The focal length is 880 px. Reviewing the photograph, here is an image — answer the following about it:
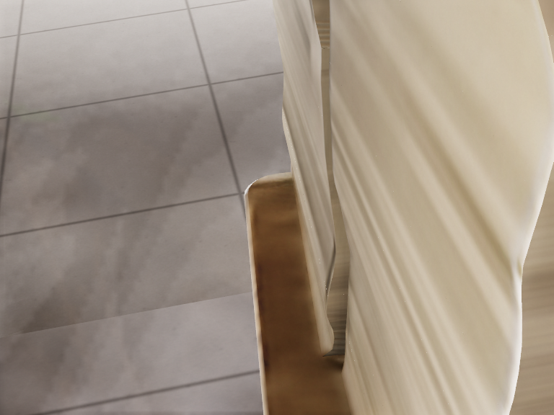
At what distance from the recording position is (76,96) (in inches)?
69.13

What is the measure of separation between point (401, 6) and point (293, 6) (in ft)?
0.603

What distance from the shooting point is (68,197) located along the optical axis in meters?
1.465

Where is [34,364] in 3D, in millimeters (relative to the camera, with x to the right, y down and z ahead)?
(-317, 207, 1152)

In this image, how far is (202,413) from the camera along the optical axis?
1060 millimetres

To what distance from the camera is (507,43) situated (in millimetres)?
137

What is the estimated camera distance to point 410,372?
0.239 meters

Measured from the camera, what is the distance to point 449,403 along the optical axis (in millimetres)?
203

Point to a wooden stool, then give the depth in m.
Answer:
(273,270), 0.456 m

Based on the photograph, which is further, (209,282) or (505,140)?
(209,282)

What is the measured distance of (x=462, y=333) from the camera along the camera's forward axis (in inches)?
7.33

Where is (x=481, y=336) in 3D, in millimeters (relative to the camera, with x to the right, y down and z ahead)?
(41, 26, 175)

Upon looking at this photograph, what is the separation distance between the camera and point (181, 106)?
168.6 centimetres

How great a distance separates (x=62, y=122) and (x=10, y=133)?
0.321ft

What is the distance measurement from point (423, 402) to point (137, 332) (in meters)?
0.990

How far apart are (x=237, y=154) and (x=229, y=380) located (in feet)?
1.738

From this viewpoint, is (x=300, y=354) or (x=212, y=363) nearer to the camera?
(x=300, y=354)

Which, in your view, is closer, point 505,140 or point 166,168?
point 505,140
